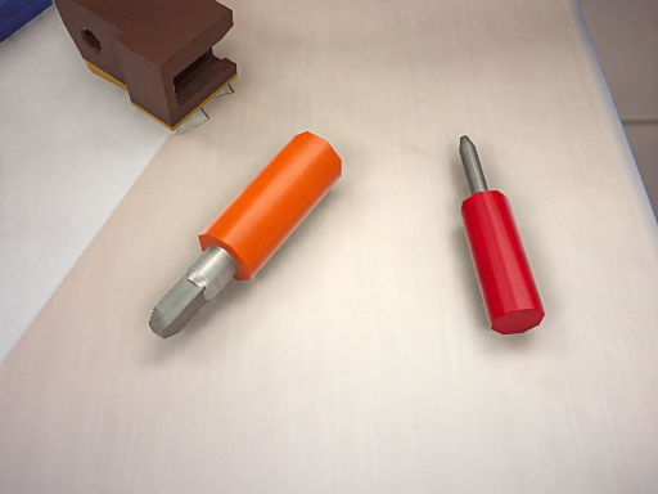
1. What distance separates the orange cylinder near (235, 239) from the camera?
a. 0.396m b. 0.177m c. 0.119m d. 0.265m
b
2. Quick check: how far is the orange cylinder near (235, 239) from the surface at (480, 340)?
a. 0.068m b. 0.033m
a
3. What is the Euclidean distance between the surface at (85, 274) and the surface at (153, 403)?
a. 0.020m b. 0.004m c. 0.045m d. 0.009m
c
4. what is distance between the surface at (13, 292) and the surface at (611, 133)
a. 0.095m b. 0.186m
b
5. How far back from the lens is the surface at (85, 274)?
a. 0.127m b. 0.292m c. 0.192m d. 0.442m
c
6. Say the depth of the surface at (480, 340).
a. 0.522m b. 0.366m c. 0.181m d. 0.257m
c
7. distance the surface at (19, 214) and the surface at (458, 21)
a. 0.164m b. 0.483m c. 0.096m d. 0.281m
a
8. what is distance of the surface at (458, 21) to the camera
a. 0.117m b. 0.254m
b
